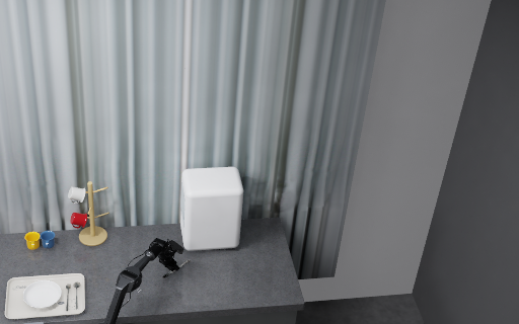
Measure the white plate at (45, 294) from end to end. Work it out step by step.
Real size ≈ 17.8 cm
Edges: (23, 294), (60, 294)
Size in the image = 60 - 23 = 37 px
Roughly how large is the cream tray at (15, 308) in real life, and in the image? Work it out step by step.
Real size ≈ 37.9 cm
Edges: (6, 299), (84, 293)
Size in the image = √((84 - 6)² + (299 - 293)²) = 78 px
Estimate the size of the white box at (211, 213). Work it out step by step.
Real size ≈ 43.9 cm
Edges: (211, 168), (211, 248)
Size in the image = 248 - 168 = 80 px
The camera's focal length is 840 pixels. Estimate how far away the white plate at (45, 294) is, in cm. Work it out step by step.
Distance = focal length · real size / size in the image = 840 · 17.8 / 37 = 404.1 cm
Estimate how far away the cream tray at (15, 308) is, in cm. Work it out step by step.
Distance = focal length · real size / size in the image = 840 · 37.9 / 78 = 408.2 cm
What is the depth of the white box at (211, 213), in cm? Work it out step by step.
Distance = focal length · real size / size in the image = 840 · 43.9 / 80 = 460.9 cm
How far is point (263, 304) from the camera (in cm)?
422.7
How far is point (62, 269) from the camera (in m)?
4.308
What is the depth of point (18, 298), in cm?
413.2
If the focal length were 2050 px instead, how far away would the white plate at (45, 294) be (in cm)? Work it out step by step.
Distance = focal length · real size / size in the image = 2050 · 17.8 / 37 = 986.2 cm
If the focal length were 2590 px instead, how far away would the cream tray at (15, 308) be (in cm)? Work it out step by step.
Distance = focal length · real size / size in the image = 2590 · 37.9 / 78 = 1258.5 cm
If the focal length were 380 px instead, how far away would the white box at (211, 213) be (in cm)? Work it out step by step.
Distance = focal length · real size / size in the image = 380 · 43.9 / 80 = 208.5 cm
